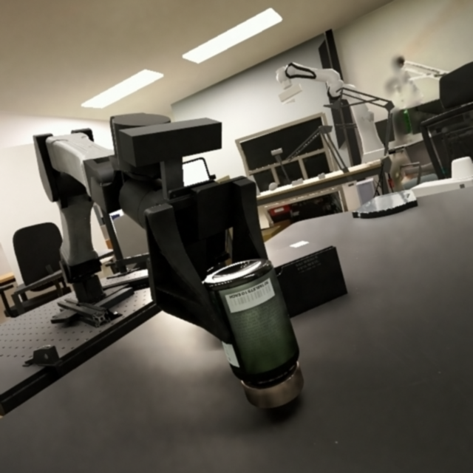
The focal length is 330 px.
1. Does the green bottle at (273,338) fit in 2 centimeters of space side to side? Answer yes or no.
no
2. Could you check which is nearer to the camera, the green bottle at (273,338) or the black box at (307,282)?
the green bottle
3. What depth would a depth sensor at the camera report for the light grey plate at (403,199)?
98.6 centimeters
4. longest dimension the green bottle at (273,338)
10.6 centimeters
